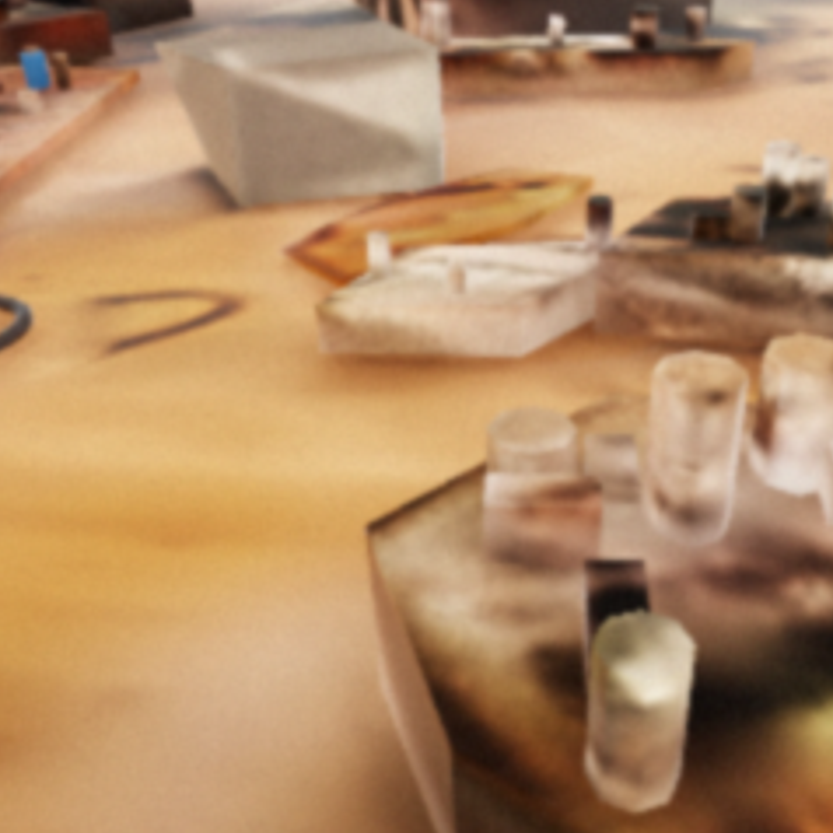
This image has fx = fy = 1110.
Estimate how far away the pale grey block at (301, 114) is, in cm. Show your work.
Actual size: about 6.1 cm
Edge pixels: (189, 125), (440, 102)
Size in the image = sqrt((440 - 189)^2 + (125 - 102)^2) = 252 px
Distance = focal length * actual size / size in the image = 1110 * 6.1 / 252 = 26.9 cm
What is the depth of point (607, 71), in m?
0.337
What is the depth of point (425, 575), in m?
0.115
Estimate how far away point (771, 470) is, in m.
0.129
